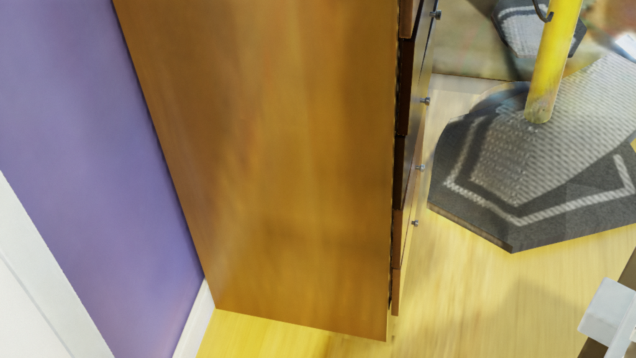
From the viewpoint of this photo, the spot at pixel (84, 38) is 91 centimeters away.
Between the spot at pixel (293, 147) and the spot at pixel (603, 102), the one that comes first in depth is the spot at pixel (293, 147).
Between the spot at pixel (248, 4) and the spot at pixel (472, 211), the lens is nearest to the spot at pixel (248, 4).
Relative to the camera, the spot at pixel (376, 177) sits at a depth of 108 centimeters.
